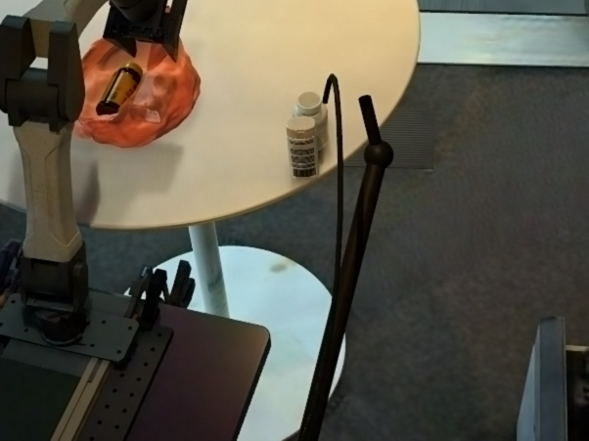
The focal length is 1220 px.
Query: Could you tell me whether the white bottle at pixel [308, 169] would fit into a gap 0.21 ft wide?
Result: yes
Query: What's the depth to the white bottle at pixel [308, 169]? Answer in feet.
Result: 6 ft
